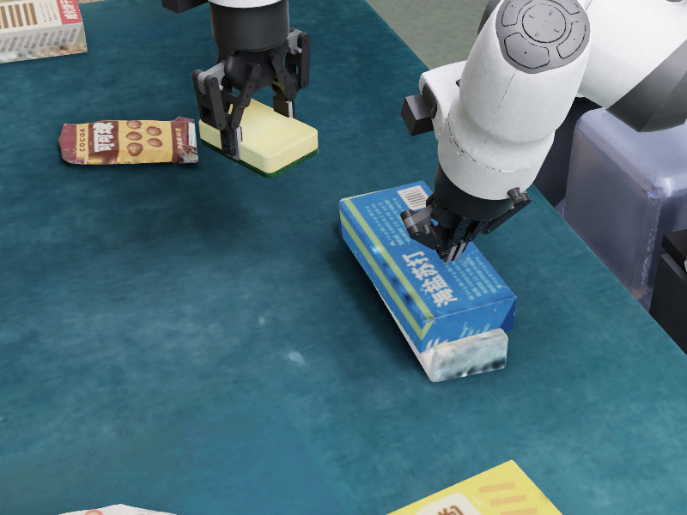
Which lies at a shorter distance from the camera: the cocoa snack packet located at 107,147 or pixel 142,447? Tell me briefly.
I'd say pixel 142,447.
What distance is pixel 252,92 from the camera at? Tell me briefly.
Around 1.13 m.
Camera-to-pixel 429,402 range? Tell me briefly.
Looks like 1.09 m.
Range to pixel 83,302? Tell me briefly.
Maybe 1.21 m.
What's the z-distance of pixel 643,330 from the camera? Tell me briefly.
Its depth is about 1.17 m.
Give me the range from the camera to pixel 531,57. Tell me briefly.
Roughly 0.82 m from the viewpoint.
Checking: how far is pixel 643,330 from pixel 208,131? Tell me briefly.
approx 0.49 m
